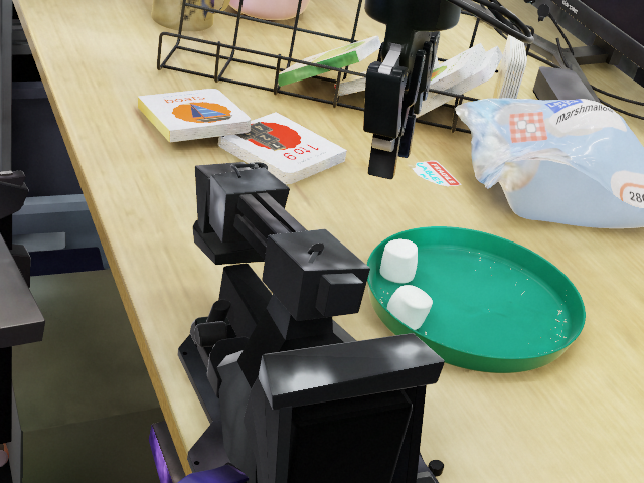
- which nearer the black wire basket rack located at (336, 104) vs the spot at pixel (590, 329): the spot at pixel (590, 329)
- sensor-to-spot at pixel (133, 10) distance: 1.31 m
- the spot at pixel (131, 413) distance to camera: 1.53 m
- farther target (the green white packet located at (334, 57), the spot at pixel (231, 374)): the green white packet located at (334, 57)
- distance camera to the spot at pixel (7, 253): 0.92 m
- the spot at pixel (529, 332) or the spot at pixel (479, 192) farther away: the spot at pixel (479, 192)
